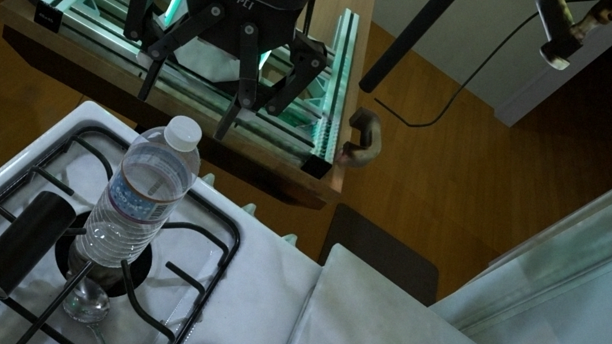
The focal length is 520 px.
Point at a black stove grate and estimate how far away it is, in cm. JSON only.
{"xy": [172, 342], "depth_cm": 48.8}
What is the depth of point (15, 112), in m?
1.688
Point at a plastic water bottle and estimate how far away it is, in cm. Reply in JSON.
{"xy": [129, 203], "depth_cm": 44.7}
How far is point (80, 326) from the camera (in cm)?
50.3
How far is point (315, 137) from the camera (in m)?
0.856
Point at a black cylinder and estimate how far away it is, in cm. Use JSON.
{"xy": [0, 265], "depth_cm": 42.1}
